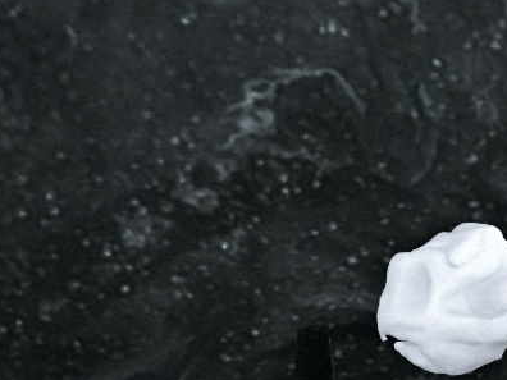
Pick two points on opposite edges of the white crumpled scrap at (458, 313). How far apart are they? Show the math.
Real size ≈ 3.2 cm
Edges: (427, 243), (482, 365)
Size in pixels = √((482 − 427)² + (365 − 243)²) = 134 px
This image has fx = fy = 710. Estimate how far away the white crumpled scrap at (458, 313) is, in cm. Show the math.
Distance from the camera = focal length × real size ÷ size in pixels = 710 × 3.2 ÷ 134 = 17.0 cm
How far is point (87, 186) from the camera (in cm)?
17.4
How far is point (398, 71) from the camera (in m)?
0.167
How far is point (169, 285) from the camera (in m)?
0.184
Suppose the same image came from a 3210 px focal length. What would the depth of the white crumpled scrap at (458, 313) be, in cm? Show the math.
Distance from the camera = focal length × real size ÷ size in pixels = 3210 × 3.2 ÷ 134 = 76.7 cm
